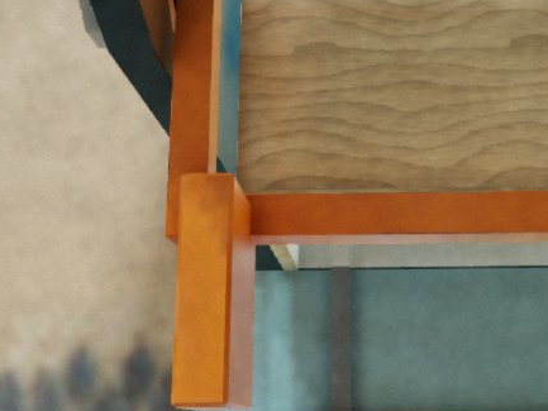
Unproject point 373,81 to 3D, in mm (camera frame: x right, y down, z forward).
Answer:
(29, -36, 225)

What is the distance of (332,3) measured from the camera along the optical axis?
235mm

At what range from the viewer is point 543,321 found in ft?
0.99

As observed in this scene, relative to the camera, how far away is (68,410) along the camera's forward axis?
32.6cm

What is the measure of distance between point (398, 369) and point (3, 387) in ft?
0.54

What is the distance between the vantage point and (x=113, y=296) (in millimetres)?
338

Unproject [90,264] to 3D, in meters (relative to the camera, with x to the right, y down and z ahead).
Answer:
(-0.077, 0.026, 0.344)

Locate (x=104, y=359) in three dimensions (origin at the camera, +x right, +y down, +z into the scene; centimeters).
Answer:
(-7.0, 6.5, 33.1)

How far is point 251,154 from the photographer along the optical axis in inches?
8.81

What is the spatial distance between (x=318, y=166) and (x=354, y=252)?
0.11 m

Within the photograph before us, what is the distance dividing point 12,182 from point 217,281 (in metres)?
0.22

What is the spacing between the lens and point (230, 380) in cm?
16.6

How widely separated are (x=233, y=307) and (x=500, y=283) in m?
0.17

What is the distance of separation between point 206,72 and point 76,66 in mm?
180

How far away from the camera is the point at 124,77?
1.206 ft

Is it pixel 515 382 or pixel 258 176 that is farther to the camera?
pixel 515 382

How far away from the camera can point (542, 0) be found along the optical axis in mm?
226

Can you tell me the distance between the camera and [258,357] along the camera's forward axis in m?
0.31

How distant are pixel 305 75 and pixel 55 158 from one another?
0.17 m
